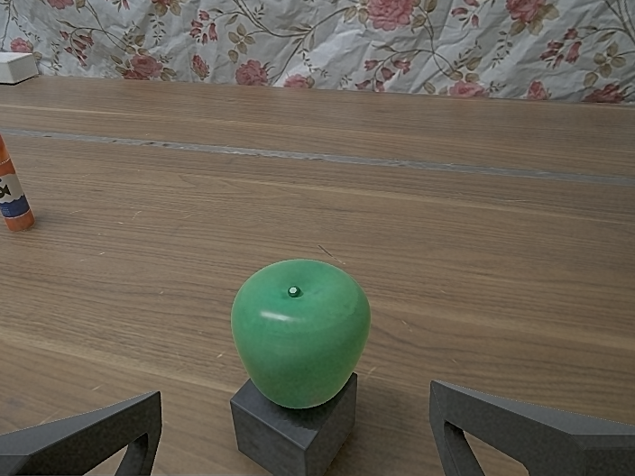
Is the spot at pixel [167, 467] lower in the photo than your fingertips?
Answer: yes
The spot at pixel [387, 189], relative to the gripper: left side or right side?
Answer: right
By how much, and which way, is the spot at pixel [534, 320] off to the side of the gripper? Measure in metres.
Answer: right by 0.191 metres
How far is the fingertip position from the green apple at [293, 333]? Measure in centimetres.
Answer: 6.2 centimetres
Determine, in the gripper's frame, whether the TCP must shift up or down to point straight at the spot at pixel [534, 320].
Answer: down
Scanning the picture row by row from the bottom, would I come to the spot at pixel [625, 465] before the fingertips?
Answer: yes
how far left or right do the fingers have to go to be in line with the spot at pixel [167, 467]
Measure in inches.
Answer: left by 3.0 inches
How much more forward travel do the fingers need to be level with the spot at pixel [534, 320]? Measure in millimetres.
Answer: 211 millimetres
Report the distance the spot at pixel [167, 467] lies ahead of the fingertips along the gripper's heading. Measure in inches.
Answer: 4.6 inches
